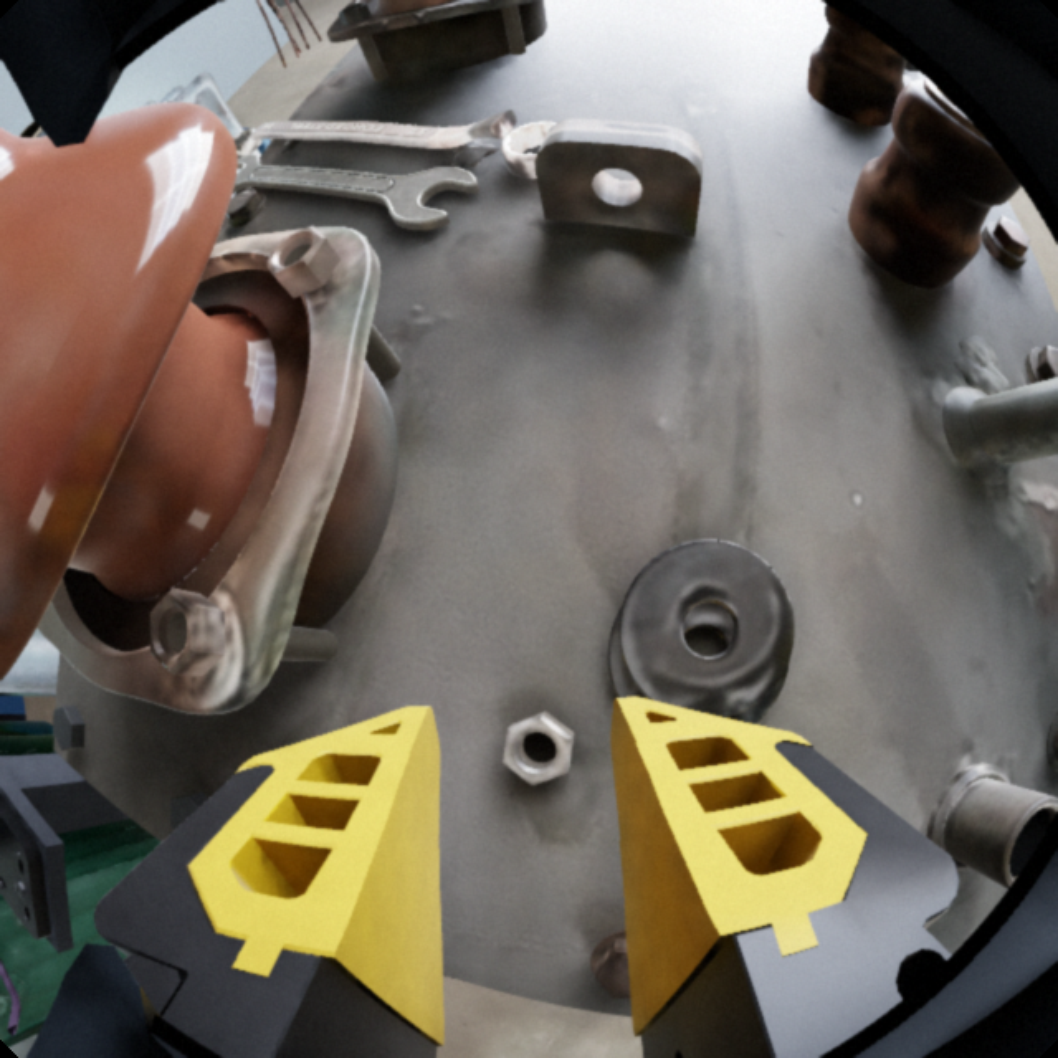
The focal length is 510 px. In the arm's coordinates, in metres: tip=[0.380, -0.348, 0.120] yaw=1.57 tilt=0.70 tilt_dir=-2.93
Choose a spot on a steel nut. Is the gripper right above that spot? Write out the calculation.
Steel nut: at (564, 739)
Where the gripper would land: (543, 703)
Offset right in the picture ≈ 0.006 m
Offset up in the picture ≈ -0.008 m
Picture right, in the arm's axes = (cos(yaw), sin(yaw)) = (cos(1.57), sin(1.57)) = (0.001, 1.000)
Picture up, in the arm's axes = (-sin(yaw), cos(yaw)) = (-1.000, 0.001)
Move = offset right · picture right + offset up · picture up = 0.006 · (0.001, 1.000) + (-0.008) · (-1.000, 0.001) = (0.008, 0.006) m
Target = tip + move = (0.380, -0.348) + (0.008, 0.006) = (0.388, -0.342) m
Length of the move = √(0.008² + 0.006²) = 0.010 m
Lined up (within 0.02 m)? 0.010 < 0.02, so yes
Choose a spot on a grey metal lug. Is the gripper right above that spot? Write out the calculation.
Grey metal lug: at (671, 149)
Where the gripper would land: (543, 703)
Offset right in the picture ≈ 0.050 m
Offset up in the picture ≈ 0.144 m
Picture right, in the arm's axes = (cos(yaw), sin(yaw)) = (cos(1.57), sin(1.57)) = (0.001, 1.000)
Picture up, in the arm's axes = (-sin(yaw), cos(yaw)) = (-1.000, 0.001)
Move = offset right · picture right + offset up · picture up = 0.050 · (0.001, 1.000) + 0.144 · (-1.000, 0.001) = (-0.144, 0.050) m
Target = tip + move = (0.380, -0.348) + (-0.144, 0.050) = (0.236, -0.298) m
Length of the move = √((-0.144)² + 0.050²) = 0.152 m
Lined up (within 0.02 m)? 0.152 ≥ 0.02, so no
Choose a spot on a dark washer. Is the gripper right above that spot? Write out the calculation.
Dark washer: at (681, 683)
Where the gripper would land: (543, 703)
Offset right in the picture ≈ 0.034 m
Offset up in the picture ≈ 0.004 m
Picture right, in the arm's axes = (cos(yaw), sin(yaw)) = (cos(1.57), sin(1.57)) = (0.001, 1.000)
Picture up, in the arm's axes = (-sin(yaw), cos(yaw)) = (-1.000, 0.001)
Move = offset right · picture right + offset up · picture up = 0.034 · (0.001, 1.000) + 0.004 · (-1.000, 0.001) = (-0.004, 0.034) m
Target = tip + move = (0.380, -0.348) + (-0.004, 0.034) = (0.376, -0.314) m
Length of the move = √((-0.004)² + 0.034²) = 0.034 m
Lined up (within 0.02 m)? 0.034 ≥ 0.02, so no
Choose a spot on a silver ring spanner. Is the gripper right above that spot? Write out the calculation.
Silver ring spanner: at (419, 133)
Where the gripper would land: (543, 703)
Offset right in the picture ≈ -0.043 m
Offset up in the picture ≈ 0.228 m
Picture right, in the arm's axes = (cos(yaw), sin(yaw)) = (cos(1.57), sin(1.57)) = (0.001, 1.000)
Picture up, in the arm's axes = (-sin(yaw), cos(yaw)) = (-1.000, 0.001)
Move = offset right · picture right + offset up · picture up = -0.043 · (0.001, 1.000) + 0.228 · (-1.000, 0.001) = (-0.228, -0.043) m
Target = tip + move = (0.380, -0.348) + (-0.228, -0.043) = (0.152, -0.391) m
Length of the move = √((-0.228)² + (-0.043)²) = 0.232 m
Lined up (within 0.02 m)? 0.232 ≥ 0.02, so no
